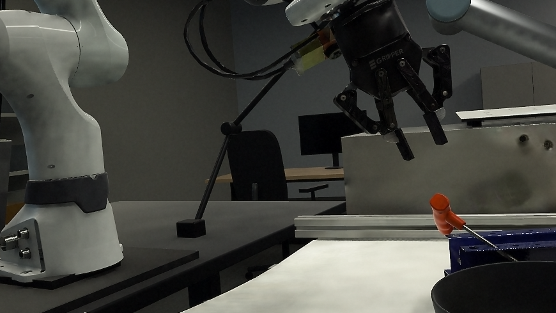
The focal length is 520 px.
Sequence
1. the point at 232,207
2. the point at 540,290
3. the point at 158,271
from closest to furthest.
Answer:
1. the point at 540,290
2. the point at 158,271
3. the point at 232,207

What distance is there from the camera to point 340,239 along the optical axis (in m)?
1.042

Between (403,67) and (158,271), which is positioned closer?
(403,67)

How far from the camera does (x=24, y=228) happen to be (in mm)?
771

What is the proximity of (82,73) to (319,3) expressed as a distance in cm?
45.0

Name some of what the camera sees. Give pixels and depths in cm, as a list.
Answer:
- orange handled wrench [444,223]: 59.5 cm

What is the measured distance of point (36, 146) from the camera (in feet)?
2.483

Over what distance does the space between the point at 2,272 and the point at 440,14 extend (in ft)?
3.449

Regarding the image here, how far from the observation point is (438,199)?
575mm

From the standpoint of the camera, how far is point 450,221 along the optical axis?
578mm

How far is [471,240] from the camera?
0.608m

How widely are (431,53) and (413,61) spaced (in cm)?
2.1

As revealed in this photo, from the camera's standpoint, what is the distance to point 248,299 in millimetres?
693

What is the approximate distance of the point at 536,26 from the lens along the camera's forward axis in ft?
3.935

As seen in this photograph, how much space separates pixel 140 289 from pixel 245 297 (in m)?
0.155

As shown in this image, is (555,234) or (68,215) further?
(68,215)

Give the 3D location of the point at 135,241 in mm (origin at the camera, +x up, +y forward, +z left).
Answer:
(-178, 1093, 298)

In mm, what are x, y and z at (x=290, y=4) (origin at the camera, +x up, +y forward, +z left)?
(154, 527, -13)
